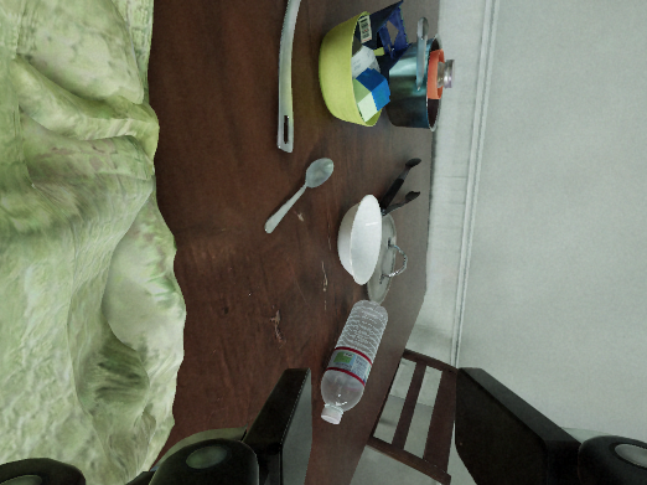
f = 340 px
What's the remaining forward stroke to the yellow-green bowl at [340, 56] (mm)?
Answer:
281 mm
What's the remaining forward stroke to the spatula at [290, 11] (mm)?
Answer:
237 mm
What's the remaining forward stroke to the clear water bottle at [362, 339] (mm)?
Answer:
429 mm
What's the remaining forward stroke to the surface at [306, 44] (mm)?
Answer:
282 mm
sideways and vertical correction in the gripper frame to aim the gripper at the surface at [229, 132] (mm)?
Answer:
left: 105 mm, up: 141 mm
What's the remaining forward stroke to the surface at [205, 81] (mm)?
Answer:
166 mm
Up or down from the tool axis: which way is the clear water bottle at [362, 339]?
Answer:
down
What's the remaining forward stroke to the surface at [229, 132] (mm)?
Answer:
194 mm
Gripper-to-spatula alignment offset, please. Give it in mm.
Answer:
left: 61 mm, up: 269 mm
